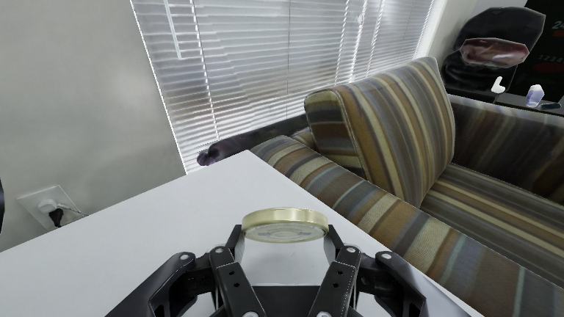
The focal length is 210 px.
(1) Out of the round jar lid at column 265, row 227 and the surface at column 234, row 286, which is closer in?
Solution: The surface at column 234, row 286 is nearer.
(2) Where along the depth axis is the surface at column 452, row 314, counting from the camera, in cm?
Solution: Estimated at 7.8 cm.
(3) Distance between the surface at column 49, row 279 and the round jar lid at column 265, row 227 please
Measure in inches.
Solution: Looks like 7.9 in.
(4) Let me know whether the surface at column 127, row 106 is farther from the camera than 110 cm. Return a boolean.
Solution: False
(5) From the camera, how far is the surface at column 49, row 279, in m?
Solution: The surface at column 49, row 279 sits about 0.179 m away.
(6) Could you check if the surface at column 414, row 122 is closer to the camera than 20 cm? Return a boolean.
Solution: False
